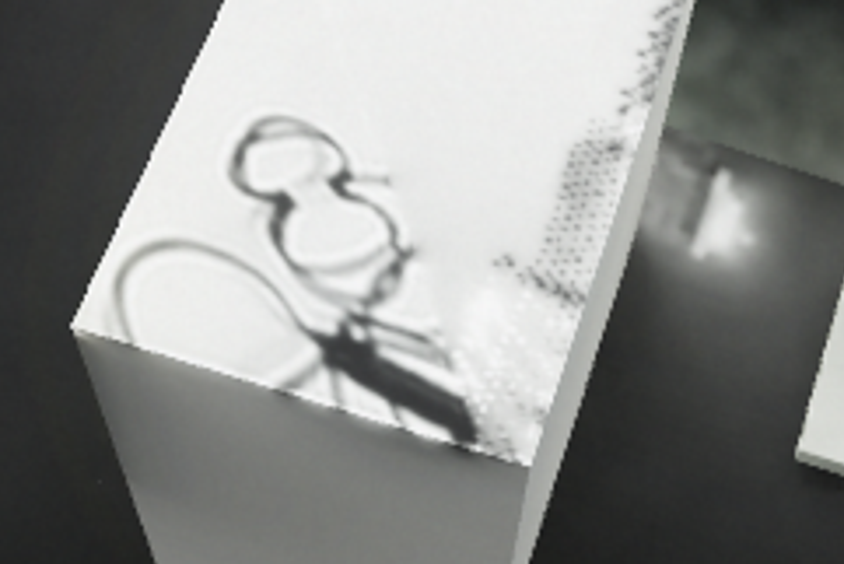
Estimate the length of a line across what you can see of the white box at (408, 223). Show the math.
Physical size ≈ 40.2 cm
Edges: (157, 142), (615, 291)
Size in the image = √((615 − 157)² + (291 − 142)²) = 482 px
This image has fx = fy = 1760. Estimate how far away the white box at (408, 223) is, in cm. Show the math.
Depth = focal length × physical size ÷ size in the image = 1760 × 40.2 ÷ 482 = 146.8 cm
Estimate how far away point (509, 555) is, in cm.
145.5
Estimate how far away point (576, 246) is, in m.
1.359
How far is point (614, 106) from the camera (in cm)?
141.5
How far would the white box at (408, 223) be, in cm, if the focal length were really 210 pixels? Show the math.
Depth = focal length × physical size ÷ size in the image = 210 × 40.2 ÷ 482 = 17.5 cm
